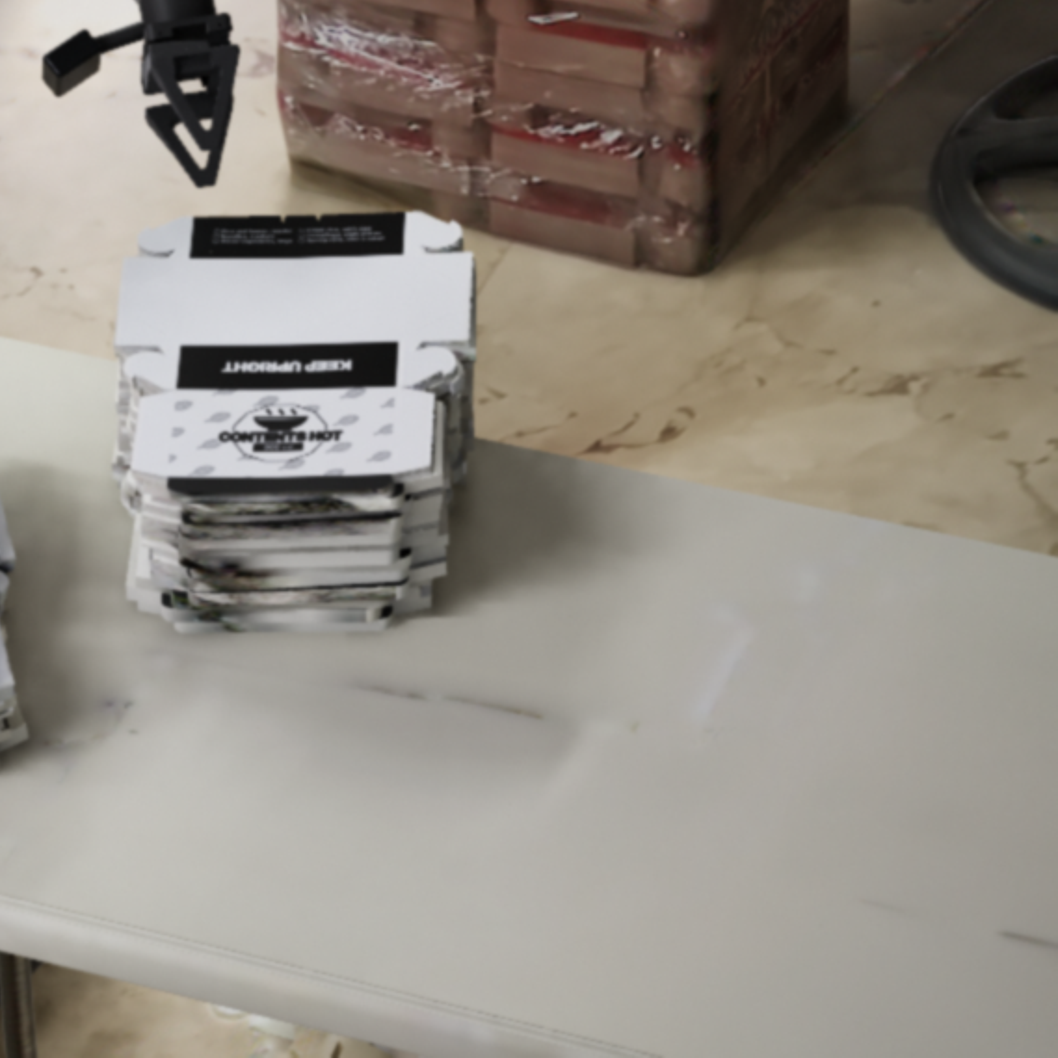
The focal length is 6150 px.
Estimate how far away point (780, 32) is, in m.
6.08
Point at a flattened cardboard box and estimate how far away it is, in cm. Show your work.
Position in the image: (268, 331)
Edges: (128, 357), (447, 351)
Span in the image = √((447 - 128)² + (357 - 351)²) = 319 px
True span ≈ 23.5 cm
Distance = focal length · true span / span in the image = 6150 · 23.5 / 319 = 453.1 cm
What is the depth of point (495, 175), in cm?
611.0
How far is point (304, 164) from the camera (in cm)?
622.4
